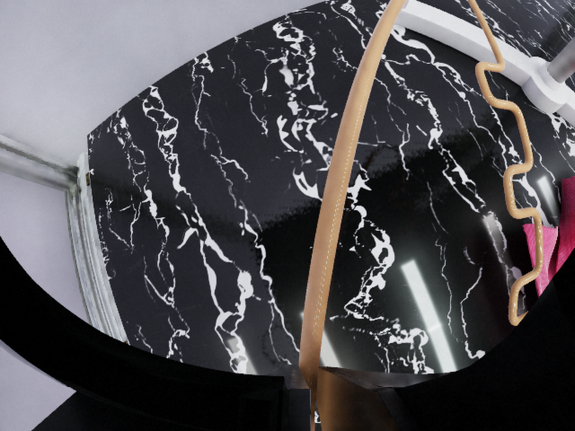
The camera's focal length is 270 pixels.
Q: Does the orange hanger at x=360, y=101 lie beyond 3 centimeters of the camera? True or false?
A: true
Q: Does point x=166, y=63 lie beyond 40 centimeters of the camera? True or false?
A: false
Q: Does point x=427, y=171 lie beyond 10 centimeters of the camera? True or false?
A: true
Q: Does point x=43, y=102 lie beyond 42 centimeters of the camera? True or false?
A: false
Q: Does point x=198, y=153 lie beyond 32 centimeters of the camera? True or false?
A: false
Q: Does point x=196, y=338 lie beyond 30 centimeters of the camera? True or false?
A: false
